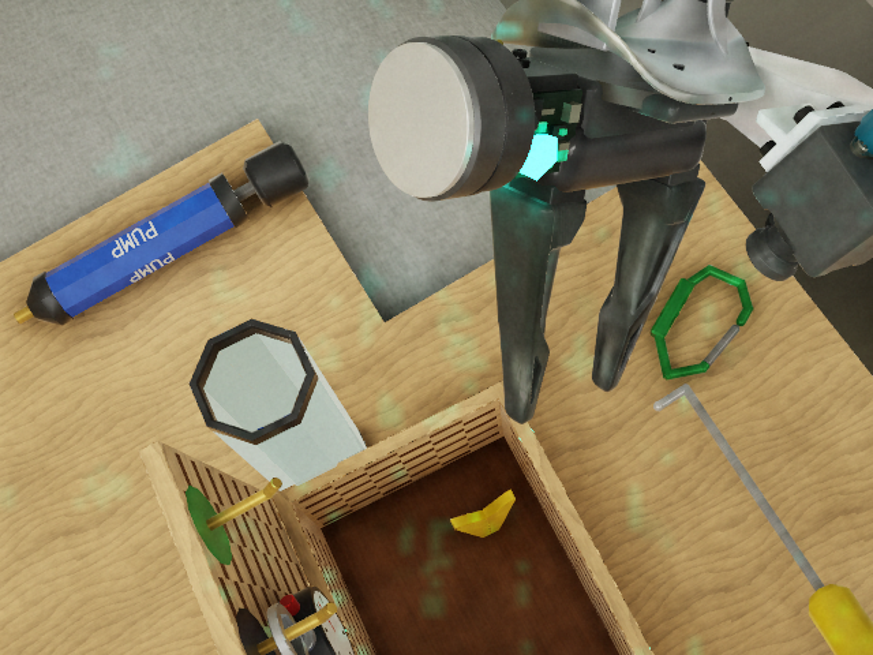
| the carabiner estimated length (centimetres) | 5.8 |
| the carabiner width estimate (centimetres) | 3.2 |
